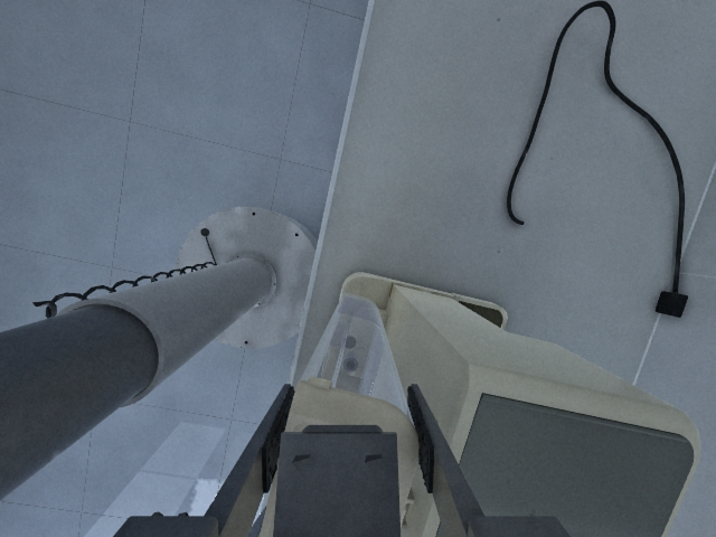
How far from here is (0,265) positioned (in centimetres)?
117.8

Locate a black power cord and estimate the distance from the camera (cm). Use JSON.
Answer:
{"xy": [677, 301], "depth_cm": 44.5}

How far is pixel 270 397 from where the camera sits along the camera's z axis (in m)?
1.32

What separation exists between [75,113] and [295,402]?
5.385ft

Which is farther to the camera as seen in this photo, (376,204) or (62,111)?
(62,111)

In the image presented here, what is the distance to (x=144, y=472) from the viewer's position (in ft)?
4.39

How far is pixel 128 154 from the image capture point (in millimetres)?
1148

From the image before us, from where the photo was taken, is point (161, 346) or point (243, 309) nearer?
point (161, 346)

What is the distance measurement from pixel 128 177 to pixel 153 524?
148.4cm

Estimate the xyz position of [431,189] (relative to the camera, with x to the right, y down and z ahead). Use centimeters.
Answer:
(11.3, -12.2, 42.7)

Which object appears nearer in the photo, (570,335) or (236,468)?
(236,468)

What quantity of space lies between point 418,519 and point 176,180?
1390 mm

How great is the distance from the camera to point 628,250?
458 millimetres

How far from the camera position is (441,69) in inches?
15.93

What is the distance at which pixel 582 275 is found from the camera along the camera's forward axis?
45.9 centimetres

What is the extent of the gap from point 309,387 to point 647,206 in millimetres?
608

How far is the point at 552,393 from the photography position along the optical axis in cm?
16.9

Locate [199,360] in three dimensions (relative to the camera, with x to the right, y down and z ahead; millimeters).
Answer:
(-736, 429, 1281)
